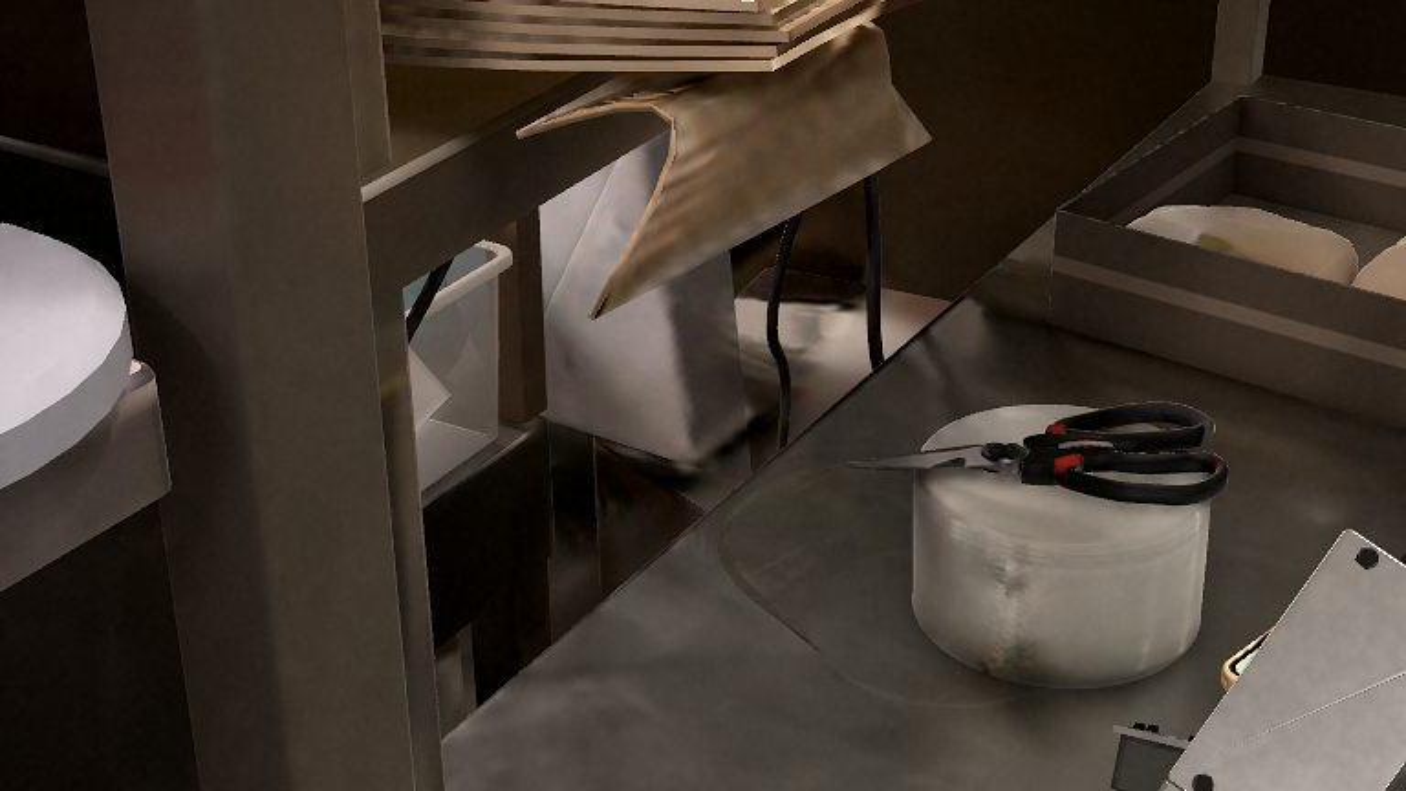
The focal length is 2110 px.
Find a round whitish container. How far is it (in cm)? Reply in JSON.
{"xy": [1048, 530], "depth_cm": 101.8}
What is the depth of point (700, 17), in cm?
40.1
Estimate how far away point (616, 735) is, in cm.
101.9
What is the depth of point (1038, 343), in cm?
139.4
